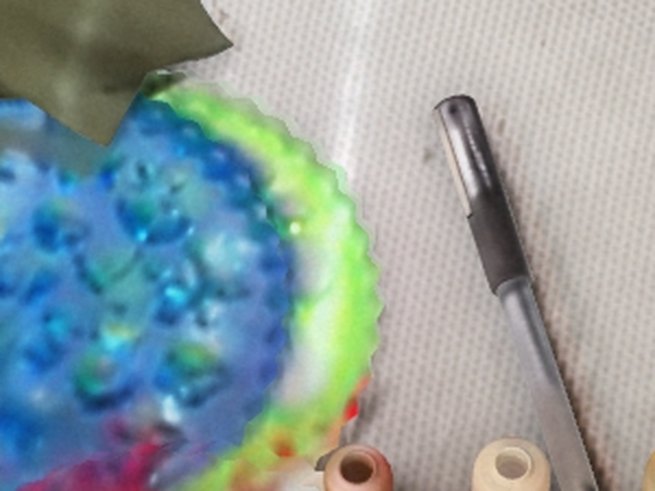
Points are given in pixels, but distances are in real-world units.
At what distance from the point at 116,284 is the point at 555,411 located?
0.445 feet

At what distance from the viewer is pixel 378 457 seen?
3.469 ft

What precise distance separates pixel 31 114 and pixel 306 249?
0.313 ft

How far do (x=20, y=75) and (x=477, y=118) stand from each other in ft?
0.45

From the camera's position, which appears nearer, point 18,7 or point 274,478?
point 274,478

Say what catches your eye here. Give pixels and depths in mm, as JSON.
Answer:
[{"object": "cream thread spool", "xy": [498, 470], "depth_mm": 1061}, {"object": "pen", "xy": [536, 339], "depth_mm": 1122}, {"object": "green scalloped disc", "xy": [324, 345], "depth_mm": 1133}]

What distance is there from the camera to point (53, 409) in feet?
3.69

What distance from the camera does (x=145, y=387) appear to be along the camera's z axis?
1.13 m

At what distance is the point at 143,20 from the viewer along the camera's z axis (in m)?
1.19

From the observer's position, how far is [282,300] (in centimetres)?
113.9

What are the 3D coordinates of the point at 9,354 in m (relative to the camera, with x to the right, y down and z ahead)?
(-0.093, 0.032, 1.134)

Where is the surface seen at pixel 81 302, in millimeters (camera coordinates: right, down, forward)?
(-72, 17, 1141)

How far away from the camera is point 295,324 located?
1137mm

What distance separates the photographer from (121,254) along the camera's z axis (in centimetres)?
114.8

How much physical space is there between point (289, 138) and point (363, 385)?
8.6 cm

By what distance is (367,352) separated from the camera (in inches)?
44.56

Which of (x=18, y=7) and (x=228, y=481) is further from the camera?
(x=18, y=7)
